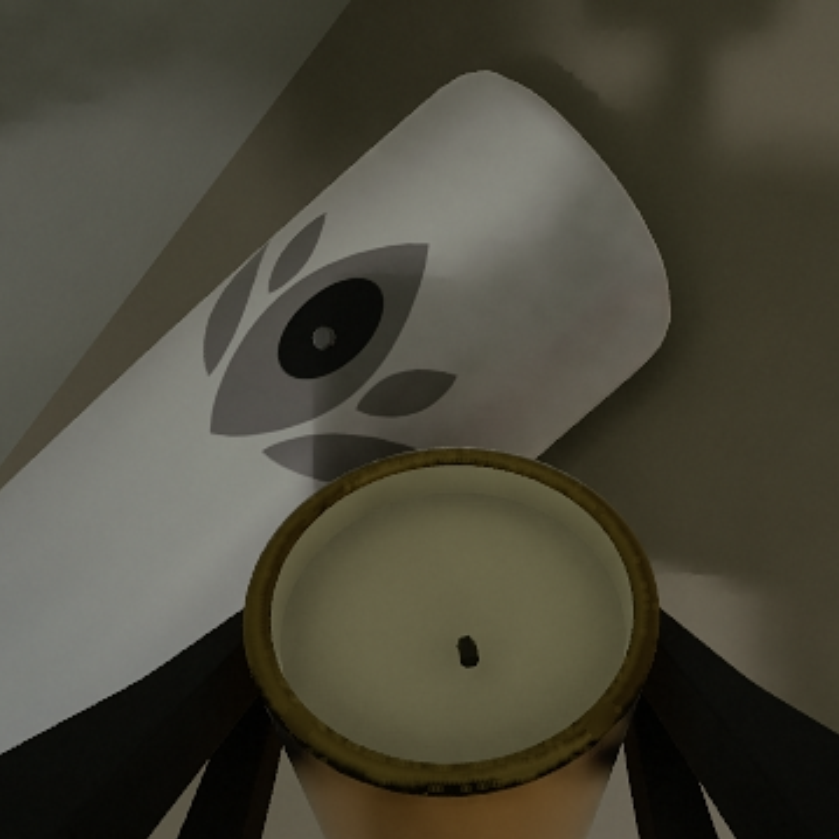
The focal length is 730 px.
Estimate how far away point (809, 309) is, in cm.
16.7
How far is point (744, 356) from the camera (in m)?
0.17
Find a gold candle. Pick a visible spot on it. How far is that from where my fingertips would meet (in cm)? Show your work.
Where the fingertips would meet: at (456, 621), depth ≈ 11.5 cm
Gold candle: at (417, 662), depth ≈ 9.3 cm
Ahead = object depth − fingertip depth = 9.3 − 11.5 = -2.2 cm
Right of the fingertips ≈ -0.4 cm
Down from the fingertips ≈ -0.1 cm
Total distance = √(ahead² + right² + down²) = √((-2.2)² + (-0.4)² + (-0.1)²) = 2.2 cm
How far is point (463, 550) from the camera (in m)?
0.11
